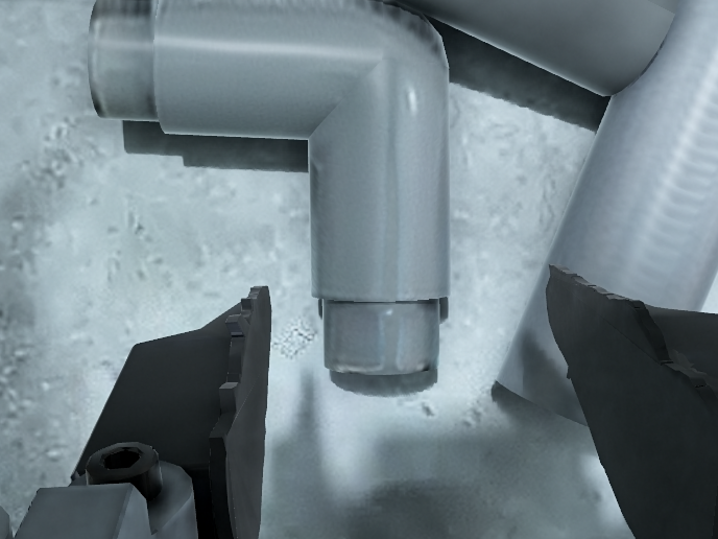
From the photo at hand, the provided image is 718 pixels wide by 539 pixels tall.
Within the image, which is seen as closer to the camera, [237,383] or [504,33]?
[237,383]

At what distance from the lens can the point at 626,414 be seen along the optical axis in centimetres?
9.7

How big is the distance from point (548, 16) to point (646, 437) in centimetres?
9.0

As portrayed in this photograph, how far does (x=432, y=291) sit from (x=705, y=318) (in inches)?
2.81

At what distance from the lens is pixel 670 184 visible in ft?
0.520

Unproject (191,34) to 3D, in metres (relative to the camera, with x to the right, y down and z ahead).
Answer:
(-0.029, -0.041, 0.157)

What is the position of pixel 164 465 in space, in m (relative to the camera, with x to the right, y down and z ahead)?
(-0.015, 0.015, 0.071)

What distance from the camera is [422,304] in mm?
166

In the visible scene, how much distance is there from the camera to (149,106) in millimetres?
164

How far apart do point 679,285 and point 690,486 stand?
0.281 feet

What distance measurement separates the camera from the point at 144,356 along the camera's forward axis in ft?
0.307

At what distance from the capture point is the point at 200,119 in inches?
6.44

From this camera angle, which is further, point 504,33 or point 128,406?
point 504,33

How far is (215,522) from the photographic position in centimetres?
7.3

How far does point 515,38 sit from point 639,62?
2.3 centimetres

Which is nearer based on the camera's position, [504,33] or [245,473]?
[245,473]

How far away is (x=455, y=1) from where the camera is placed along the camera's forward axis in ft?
0.517

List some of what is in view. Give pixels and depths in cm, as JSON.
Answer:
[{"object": "grey pipe elbow fitting", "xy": [391, 141], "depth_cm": 15.9}]
